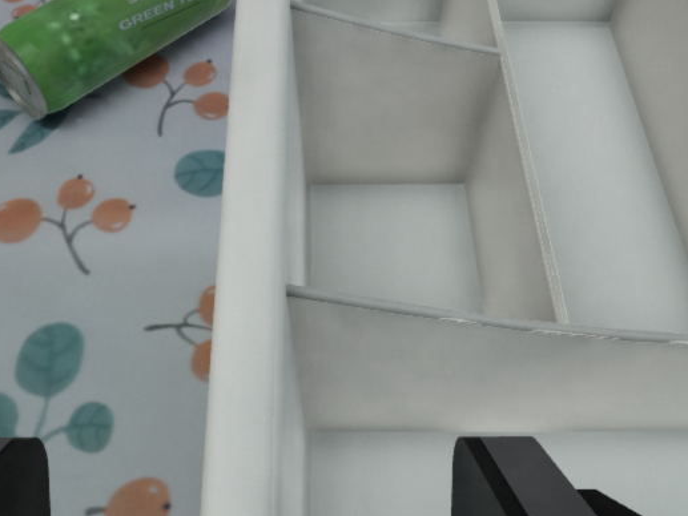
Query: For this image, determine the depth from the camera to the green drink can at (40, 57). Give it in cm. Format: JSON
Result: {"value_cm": 41.0}
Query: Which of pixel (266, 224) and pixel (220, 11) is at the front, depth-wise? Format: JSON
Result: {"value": "pixel (266, 224)"}
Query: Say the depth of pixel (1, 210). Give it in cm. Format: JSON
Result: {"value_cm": 41.2}
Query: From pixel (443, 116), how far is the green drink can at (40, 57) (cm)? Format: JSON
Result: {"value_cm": 32.0}
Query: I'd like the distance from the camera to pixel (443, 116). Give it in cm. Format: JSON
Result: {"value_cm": 16.2}
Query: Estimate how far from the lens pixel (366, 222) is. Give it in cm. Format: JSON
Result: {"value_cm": 17.4}
